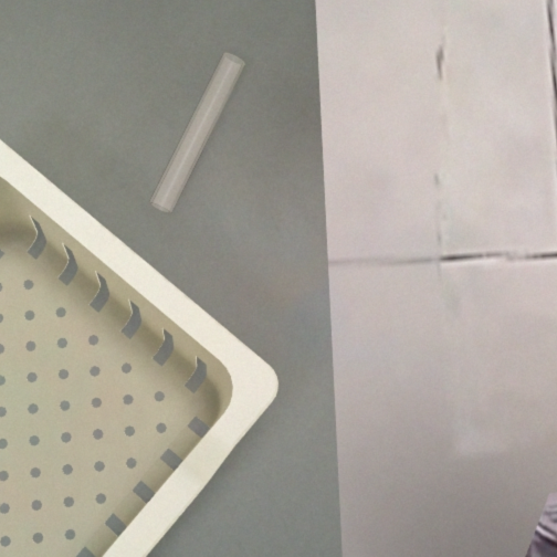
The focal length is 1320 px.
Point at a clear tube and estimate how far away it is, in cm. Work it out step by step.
Pixel: (228, 75)
Endpoints: (159, 209), (235, 56)
Size in the image = √((235 − 159)² + (209 − 56)²) = 171 px
True size ≈ 9.0 cm
Distance from the camera = focal length × true size ÷ size in the image = 1320 × 9.0 ÷ 171 = 69.5 cm
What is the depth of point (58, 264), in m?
0.670
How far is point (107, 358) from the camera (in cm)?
66.2
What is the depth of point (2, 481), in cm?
64.8
